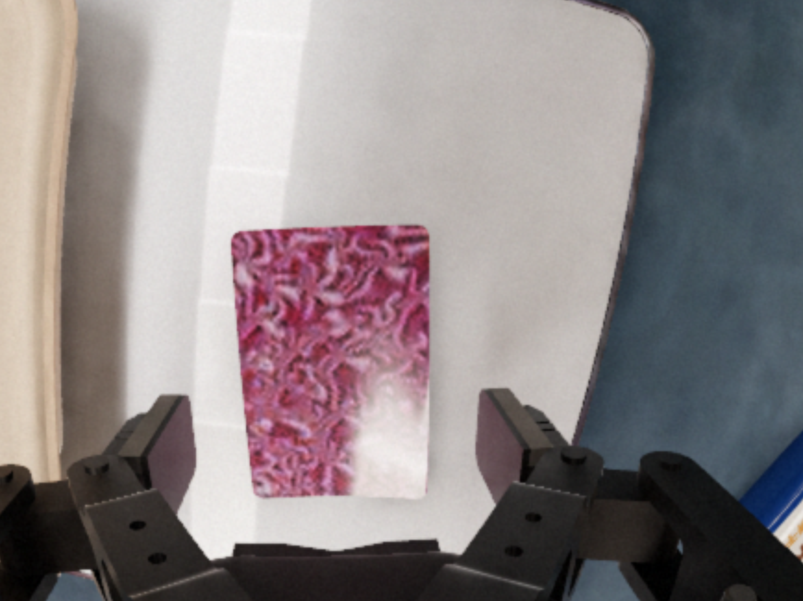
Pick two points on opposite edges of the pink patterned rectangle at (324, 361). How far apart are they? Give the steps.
Real span ≈ 5.7 cm
Opposite edges: (239, 361), (429, 361)
Span in the image = 429 − 239 = 190 px
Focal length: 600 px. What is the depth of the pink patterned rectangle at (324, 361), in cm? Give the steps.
Distance from the camera = focal length × real span ÷ span in the image = 600 × 5.7 ÷ 190 = 18.0 cm
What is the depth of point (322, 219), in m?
0.17
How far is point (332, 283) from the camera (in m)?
0.17
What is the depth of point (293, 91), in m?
0.16
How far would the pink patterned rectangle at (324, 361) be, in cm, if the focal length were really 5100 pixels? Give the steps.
Distance from the camera = focal length × real span ÷ span in the image = 5100 × 5.7 ÷ 190 = 153.0 cm
